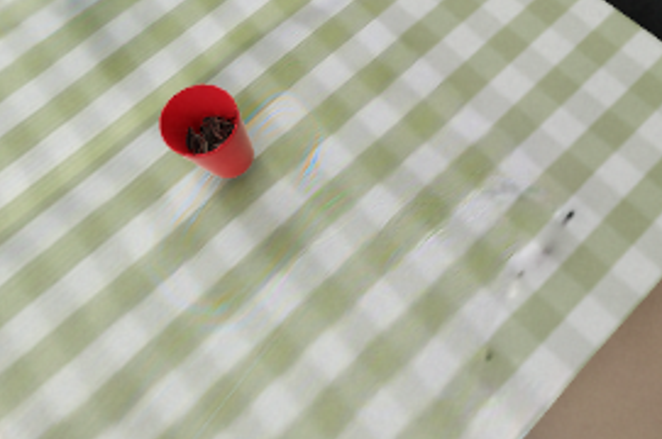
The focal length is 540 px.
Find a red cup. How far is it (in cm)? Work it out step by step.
Location: (225, 157)
Edges: (166, 102), (253, 152)
Apparent span = √((253 - 166)² + (152 - 102)²) = 100 px
True span ≈ 8.6 cm
Depth = focal length · true span / apparent span = 540 · 8.6 / 100 = 46.4 cm
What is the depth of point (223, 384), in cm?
46.3
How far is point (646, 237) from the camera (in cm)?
49.0
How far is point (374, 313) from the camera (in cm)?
47.7
